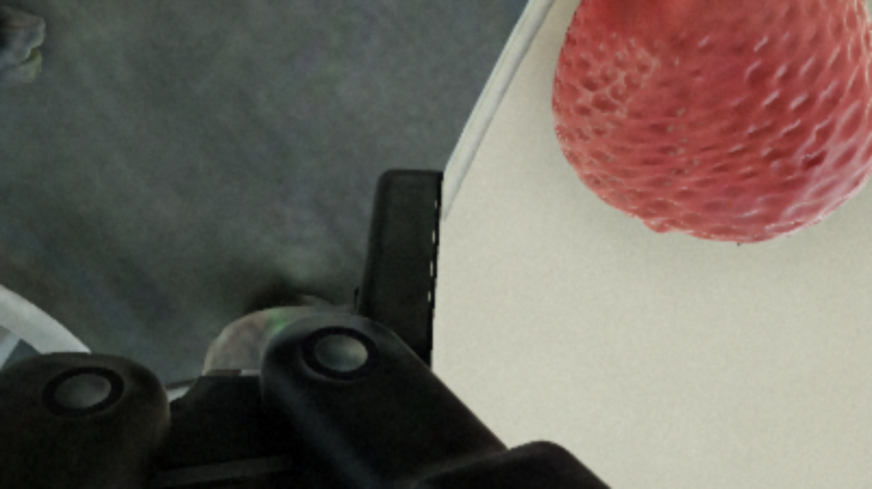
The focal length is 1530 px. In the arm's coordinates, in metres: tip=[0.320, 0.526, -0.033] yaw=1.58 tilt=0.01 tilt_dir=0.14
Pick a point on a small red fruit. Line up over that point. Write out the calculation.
Small red fruit: pixel (781, 83)
Going straight down, the gripper lands at: (735, 148)
Offset right in the picture ~ 0.004 m
Offset up in the picture ~ 0.009 m
Picture right, in the arm's axes = (cos(yaw), sin(yaw)) = (cos(1.58), sin(1.58)) = (-0.009, 1.000)
Picture up, in the arm's axes = (-sin(yaw), cos(yaw)) = (-1.000, -0.009)
Move = offset right * picture right + offset up * picture up = 0.004 * (-0.009, 1.000) + 0.009 * (-1.000, -0.009) = (-0.009, 0.004) m
New position = tip + move = (0.320, 0.526) + (-0.009, 0.004) = (0.311, 0.530) m
Length of the move = sqrt((-0.009)**2 + 0.004**2) = 0.010 m
Lined up before moving (within 0.02 m)? 0.010 < 0.02, so yes
